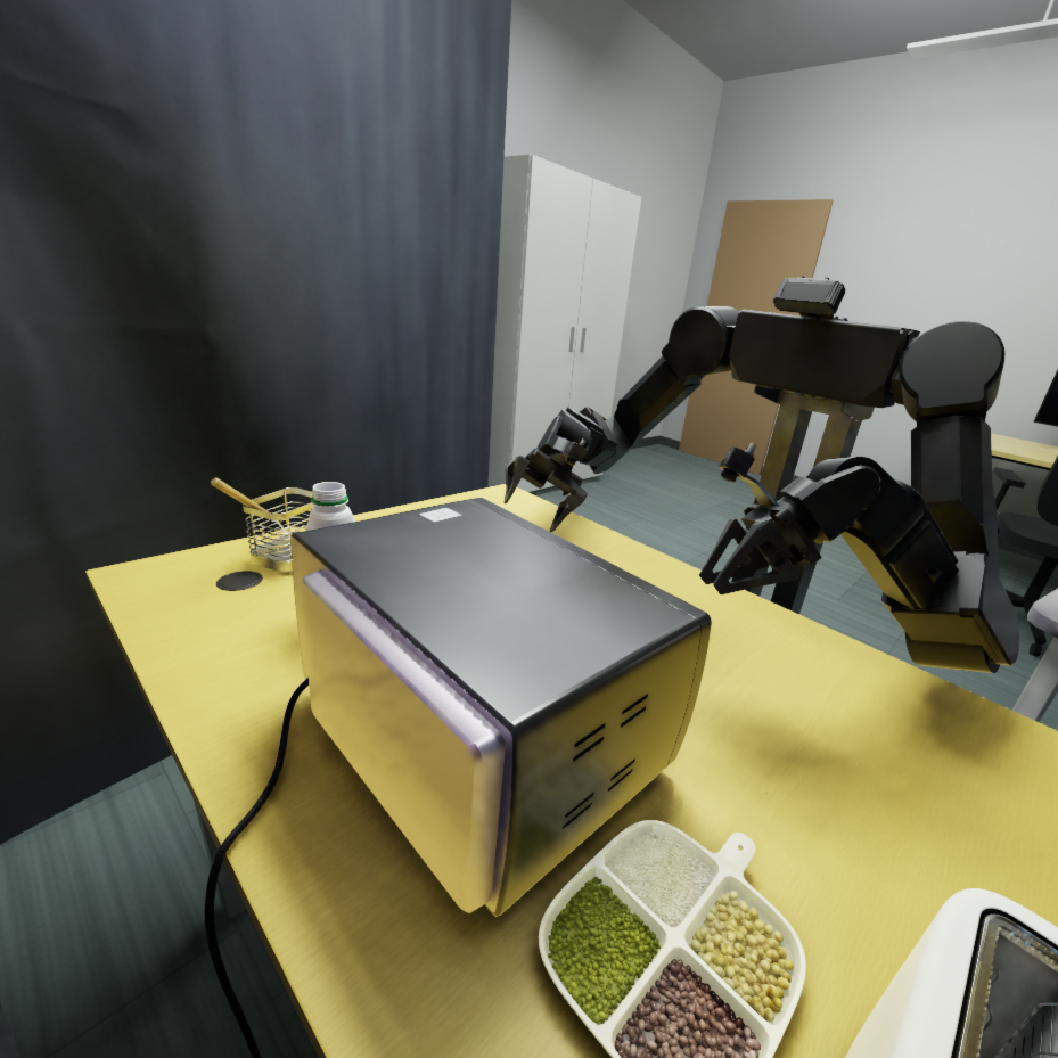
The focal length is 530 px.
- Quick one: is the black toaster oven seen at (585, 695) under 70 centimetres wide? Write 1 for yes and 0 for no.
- 1
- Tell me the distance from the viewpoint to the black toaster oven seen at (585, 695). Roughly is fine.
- 36 centimetres
